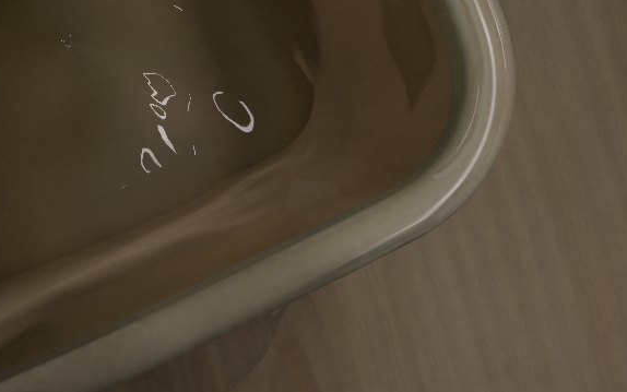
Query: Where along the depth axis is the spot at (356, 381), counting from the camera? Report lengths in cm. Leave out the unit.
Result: 30
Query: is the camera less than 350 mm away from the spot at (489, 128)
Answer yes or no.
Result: yes
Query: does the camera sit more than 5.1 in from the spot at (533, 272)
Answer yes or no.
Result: yes
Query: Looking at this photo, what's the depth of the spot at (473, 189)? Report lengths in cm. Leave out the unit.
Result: 15
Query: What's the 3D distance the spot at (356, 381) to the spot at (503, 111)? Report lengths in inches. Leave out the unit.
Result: 7
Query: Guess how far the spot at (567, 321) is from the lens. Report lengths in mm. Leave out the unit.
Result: 305
